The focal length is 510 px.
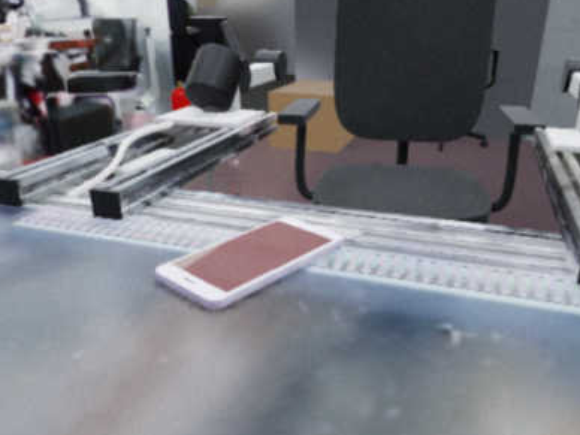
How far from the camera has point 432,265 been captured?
0.38m

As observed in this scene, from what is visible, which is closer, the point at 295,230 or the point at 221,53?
the point at 295,230

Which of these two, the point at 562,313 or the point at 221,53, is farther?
the point at 221,53

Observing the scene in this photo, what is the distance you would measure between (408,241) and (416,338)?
0.468 feet

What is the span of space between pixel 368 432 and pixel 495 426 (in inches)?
2.36

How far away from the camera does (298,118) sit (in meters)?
1.30

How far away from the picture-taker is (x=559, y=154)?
590mm

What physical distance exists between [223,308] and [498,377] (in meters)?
0.17

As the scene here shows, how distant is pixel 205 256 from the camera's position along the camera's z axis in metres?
0.38

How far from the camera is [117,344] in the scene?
0.973 feet

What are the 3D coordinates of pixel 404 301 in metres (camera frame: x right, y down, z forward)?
(0.076, 0.056, 0.336)

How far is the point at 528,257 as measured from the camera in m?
0.40

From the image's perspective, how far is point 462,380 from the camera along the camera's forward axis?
0.859ft

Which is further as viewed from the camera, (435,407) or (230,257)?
(230,257)

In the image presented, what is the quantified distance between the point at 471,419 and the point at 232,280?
17.6cm

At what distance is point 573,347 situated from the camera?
28.6 centimetres

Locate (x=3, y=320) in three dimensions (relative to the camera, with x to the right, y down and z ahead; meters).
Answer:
(-0.177, 0.064, 0.322)
